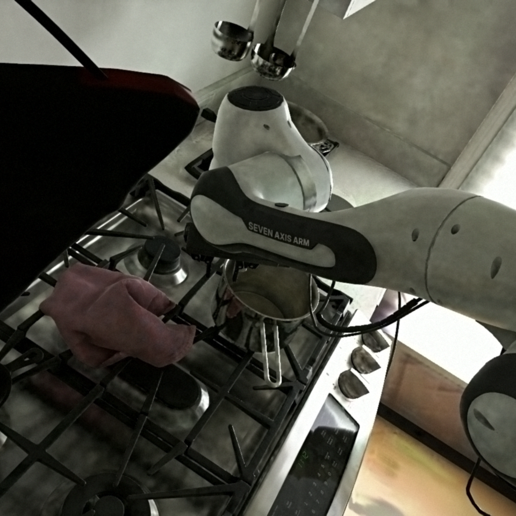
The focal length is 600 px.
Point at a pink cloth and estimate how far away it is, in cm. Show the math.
Position in the image: (130, 308)
Edge pixels: (57, 281), (173, 363)
Size in pixels = sqrt((173 - 57)^2 + (363 - 281)^2) = 142 px
Physical size: about 22.7 cm
Depth = focal length * physical size / size in pixels = 600 * 22.7 / 142 = 95.9 cm
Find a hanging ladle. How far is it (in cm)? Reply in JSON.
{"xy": [264, 67], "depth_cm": 98.5}
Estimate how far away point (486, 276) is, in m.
0.492
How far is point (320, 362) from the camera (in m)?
1.101
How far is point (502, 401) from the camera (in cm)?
44.4
